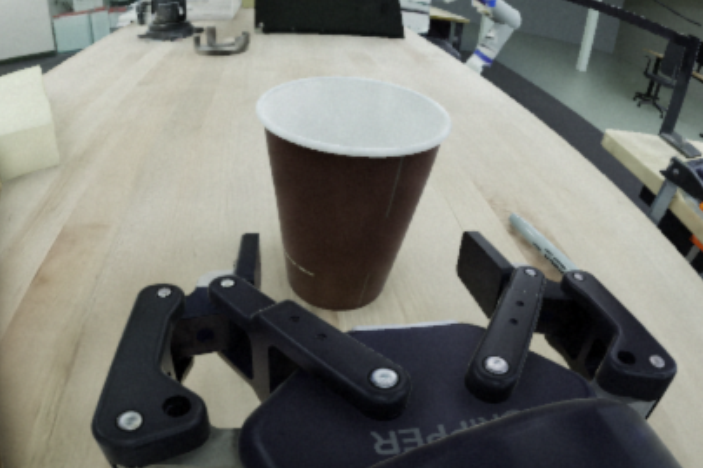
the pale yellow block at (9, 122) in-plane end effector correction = Left by 298 mm, then up by 43 mm.
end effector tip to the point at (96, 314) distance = 153 mm.
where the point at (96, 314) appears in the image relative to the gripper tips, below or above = Below.
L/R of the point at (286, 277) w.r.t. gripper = Left.
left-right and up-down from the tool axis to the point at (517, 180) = Right by 186 mm, then down by 20 mm.
